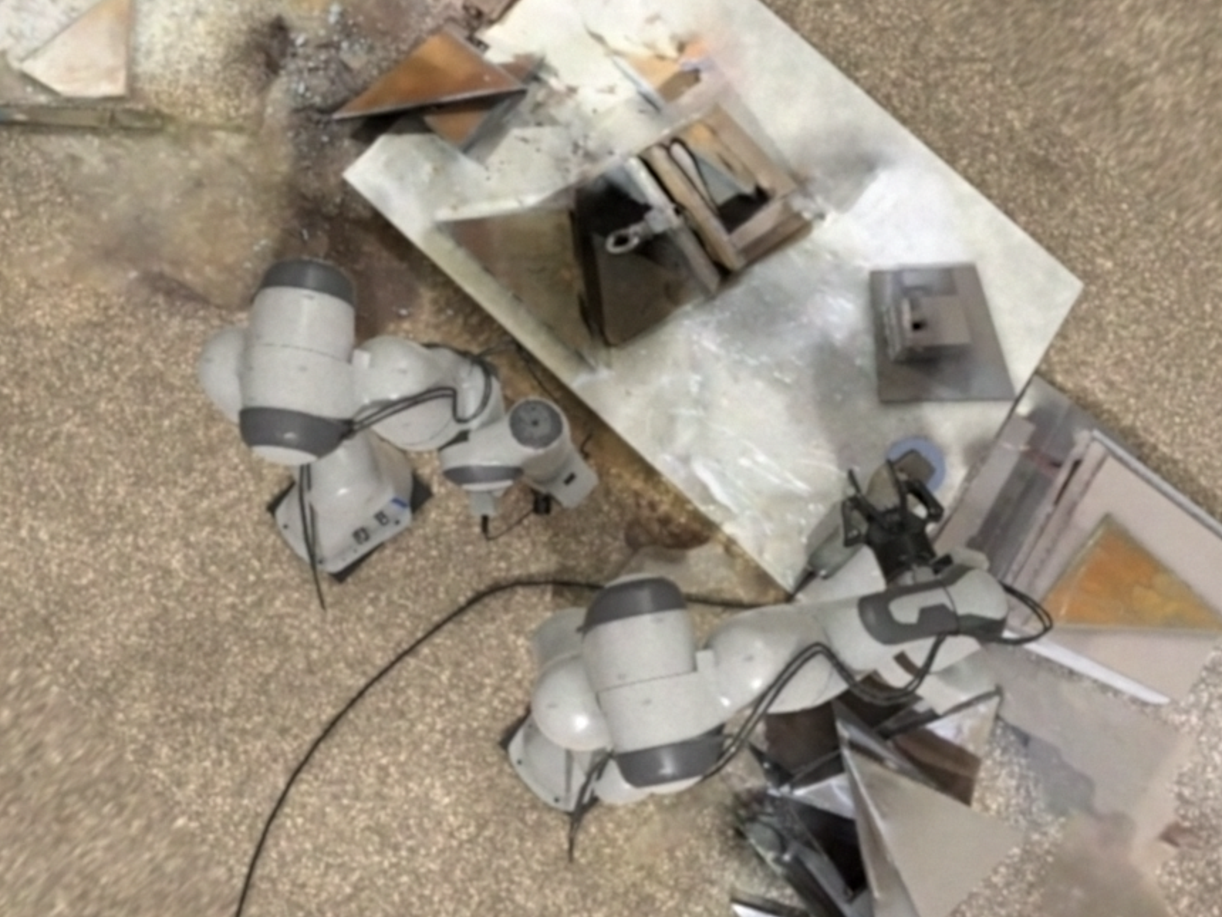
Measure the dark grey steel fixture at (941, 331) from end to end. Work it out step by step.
True span ≈ 22.4 cm
Endpoints: (939, 267), (945, 402)
Span in pixels = sqrt((945 - 939)^2 + (402 - 267)^2) = 135 px
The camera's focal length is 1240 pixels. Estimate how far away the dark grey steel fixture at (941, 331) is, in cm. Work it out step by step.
Distance from the camera = focal length * true span / span in pixels = 1240 * 22.4 / 135 = 205.7 cm
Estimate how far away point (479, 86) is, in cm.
202.4
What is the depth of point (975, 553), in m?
1.541
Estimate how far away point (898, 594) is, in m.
1.330
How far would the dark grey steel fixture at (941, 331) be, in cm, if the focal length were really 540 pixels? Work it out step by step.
Distance from the camera = focal length * true span / span in pixels = 540 * 22.4 / 135 = 89.6 cm
